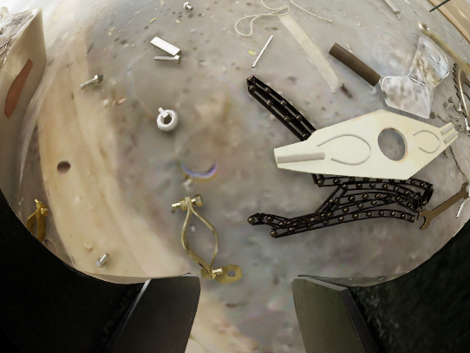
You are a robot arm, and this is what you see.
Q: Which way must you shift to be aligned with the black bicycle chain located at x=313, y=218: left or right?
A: right
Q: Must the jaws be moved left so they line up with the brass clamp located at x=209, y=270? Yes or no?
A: yes
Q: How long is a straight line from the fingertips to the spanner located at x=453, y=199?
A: ~25.2 centimeters
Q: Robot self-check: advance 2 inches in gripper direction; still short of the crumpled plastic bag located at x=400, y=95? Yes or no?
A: yes
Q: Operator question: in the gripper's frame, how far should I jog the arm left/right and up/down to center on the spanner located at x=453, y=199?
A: right by 24.2 centimeters, down by 1.5 centimeters
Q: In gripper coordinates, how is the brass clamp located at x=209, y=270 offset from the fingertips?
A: left by 2.7 centimeters, down by 3.9 centimeters, forward by 4.2 centimeters
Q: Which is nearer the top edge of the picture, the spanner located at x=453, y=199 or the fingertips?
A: the spanner located at x=453, y=199
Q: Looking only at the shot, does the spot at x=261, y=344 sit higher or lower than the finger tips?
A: lower
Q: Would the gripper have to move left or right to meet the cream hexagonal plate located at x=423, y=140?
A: right
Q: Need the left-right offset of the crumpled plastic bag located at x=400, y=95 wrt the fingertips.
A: right by 16.3 centimeters
